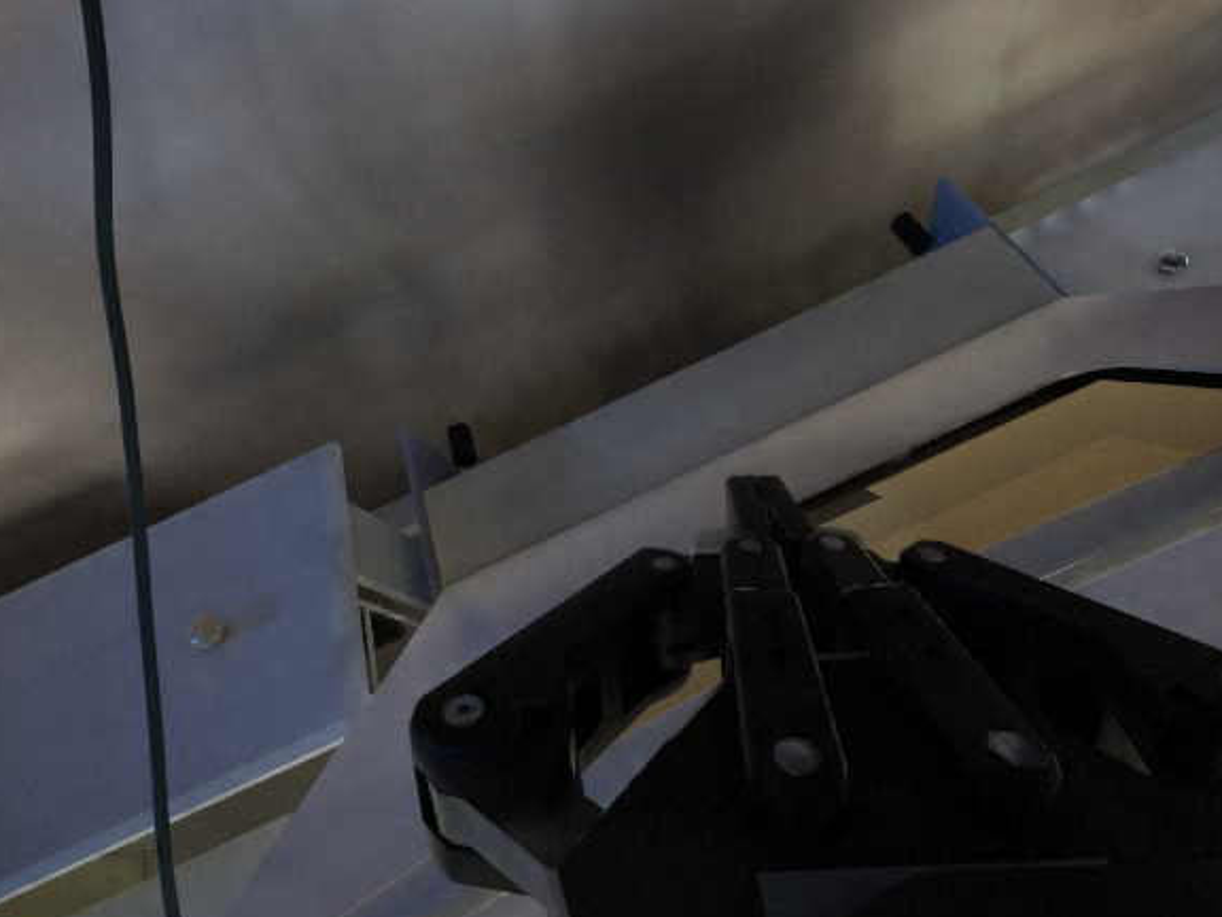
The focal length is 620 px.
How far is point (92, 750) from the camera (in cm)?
53.4
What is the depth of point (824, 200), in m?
0.780
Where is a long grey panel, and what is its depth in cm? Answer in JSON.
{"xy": [529, 478], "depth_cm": 69.0}
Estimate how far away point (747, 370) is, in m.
0.694
